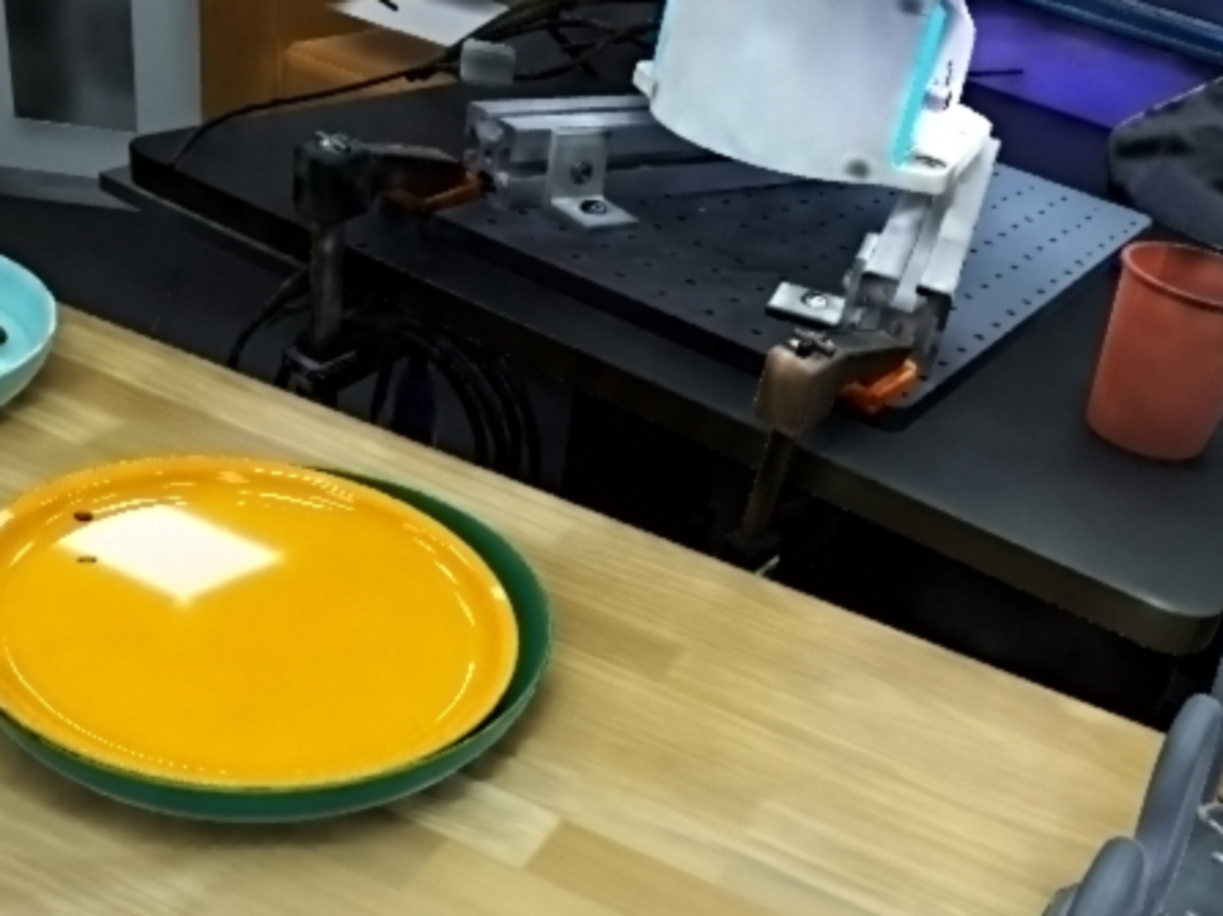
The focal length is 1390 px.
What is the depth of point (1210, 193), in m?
0.980
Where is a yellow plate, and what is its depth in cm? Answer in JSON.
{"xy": [75, 582], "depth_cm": 45.7}
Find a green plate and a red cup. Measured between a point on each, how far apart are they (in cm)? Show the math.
Green plate: pixel (538, 618), depth ≈ 49.8 cm
Red cup: pixel (1199, 314), depth ≈ 60.3 cm
Difference across the image ≈ 30.0 cm
Depth difference = 60.3 - 49.8 = 10.5 cm
Straight-line distance = sqrt(difference across the image^2 + depth difference^2) = sqrt(30.0^2 + 10.5^2) = 31.8 cm
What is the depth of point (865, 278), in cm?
63.0
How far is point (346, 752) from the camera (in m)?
0.434
